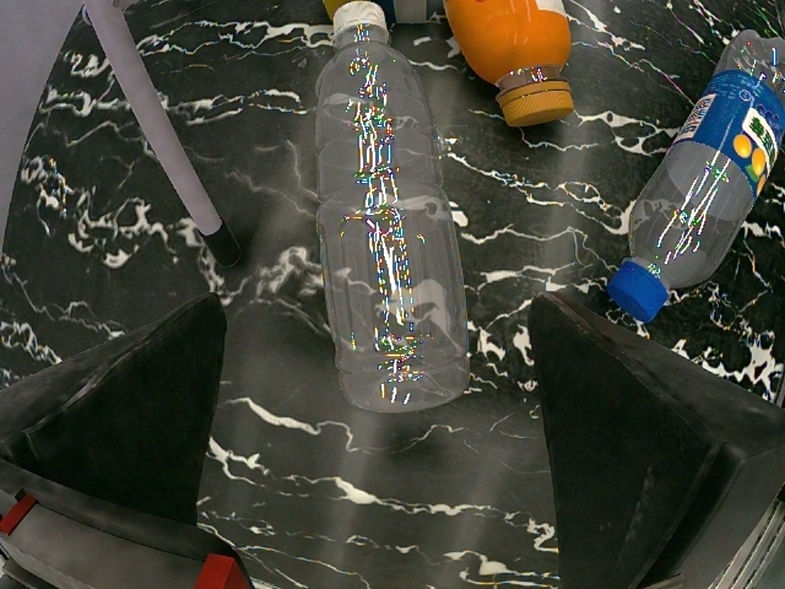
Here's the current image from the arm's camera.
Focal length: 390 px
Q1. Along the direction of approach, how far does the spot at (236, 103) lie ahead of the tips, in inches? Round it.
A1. 6 inches along the approach axis.

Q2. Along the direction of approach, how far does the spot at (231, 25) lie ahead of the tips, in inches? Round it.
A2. 7 inches along the approach axis.

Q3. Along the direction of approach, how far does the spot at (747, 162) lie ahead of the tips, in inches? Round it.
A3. 2 inches along the approach axis.

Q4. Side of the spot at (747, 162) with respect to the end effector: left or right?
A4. Right.

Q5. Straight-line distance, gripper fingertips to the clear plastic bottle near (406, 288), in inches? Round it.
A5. Around 2 inches, I'd say.

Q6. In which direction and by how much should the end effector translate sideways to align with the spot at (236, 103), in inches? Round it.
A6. Around 4 inches left.

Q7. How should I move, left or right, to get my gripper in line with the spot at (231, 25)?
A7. It's left for the spot at (231, 25).

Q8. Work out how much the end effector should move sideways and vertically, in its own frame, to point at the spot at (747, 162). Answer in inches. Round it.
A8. Go 7 inches right and 3 inches up.

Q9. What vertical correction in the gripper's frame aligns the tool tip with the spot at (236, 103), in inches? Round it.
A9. Go 4 inches up.

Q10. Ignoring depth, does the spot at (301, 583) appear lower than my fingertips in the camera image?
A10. Yes.

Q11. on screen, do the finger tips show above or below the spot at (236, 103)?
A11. The finger tips appear below the spot at (236, 103) in the photo.

